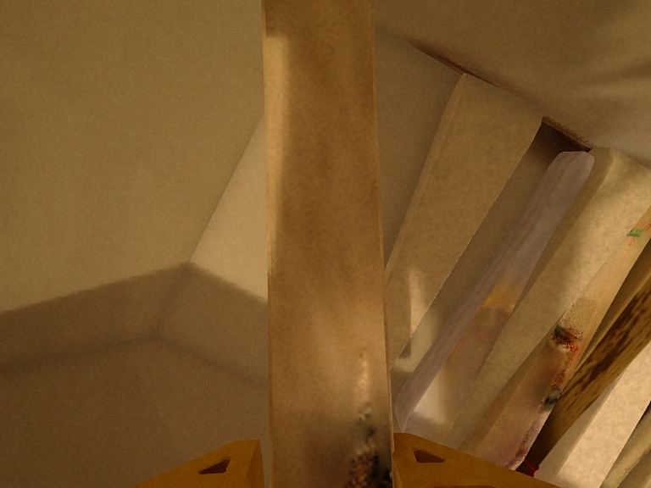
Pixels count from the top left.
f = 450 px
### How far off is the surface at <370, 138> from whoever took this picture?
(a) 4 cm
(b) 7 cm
b

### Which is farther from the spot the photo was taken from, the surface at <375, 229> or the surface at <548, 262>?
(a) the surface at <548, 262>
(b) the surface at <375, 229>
a

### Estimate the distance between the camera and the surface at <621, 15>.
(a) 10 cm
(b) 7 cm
a

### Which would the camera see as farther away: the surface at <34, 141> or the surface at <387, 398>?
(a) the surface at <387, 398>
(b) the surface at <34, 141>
b

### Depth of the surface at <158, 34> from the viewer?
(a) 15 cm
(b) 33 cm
a

